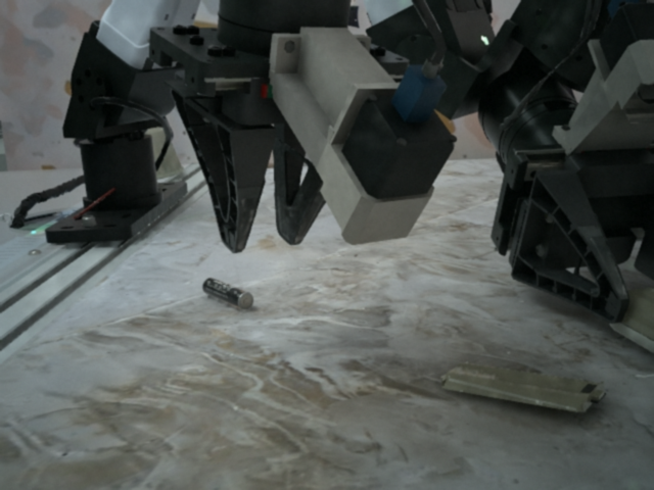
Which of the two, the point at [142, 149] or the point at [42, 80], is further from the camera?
The point at [42, 80]
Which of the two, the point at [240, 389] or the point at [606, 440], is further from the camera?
The point at [240, 389]
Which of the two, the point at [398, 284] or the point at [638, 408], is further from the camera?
The point at [398, 284]
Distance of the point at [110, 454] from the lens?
31.3 centimetres
